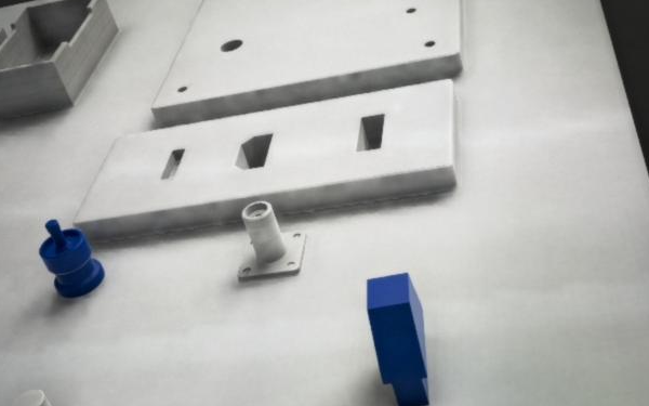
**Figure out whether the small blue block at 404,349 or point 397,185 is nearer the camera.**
the small blue block at 404,349

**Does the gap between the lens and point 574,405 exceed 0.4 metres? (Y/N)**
N

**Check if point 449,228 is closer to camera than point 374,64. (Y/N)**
Y

